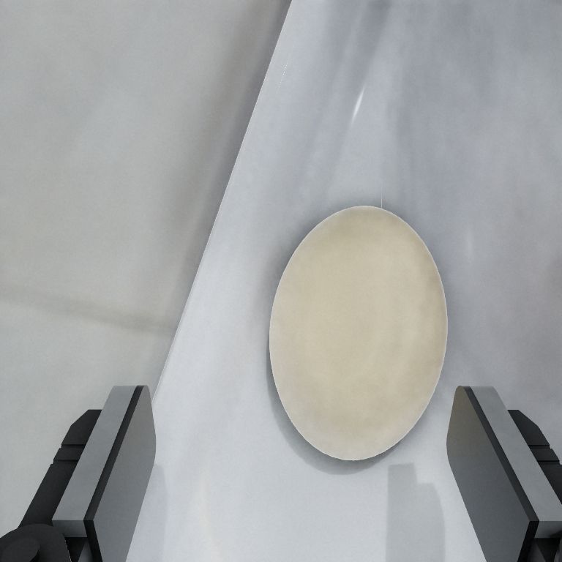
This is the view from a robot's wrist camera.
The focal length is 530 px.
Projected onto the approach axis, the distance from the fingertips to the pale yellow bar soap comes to four centimetres.
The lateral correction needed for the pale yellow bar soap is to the right.
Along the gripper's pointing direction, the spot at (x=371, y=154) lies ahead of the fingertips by ten centimetres.
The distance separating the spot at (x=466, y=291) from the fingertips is ten centimetres.
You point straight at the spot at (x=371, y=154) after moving three centimetres to the right and four centimetres up.
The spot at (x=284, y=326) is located five centimetres from the end effector's fingertips.
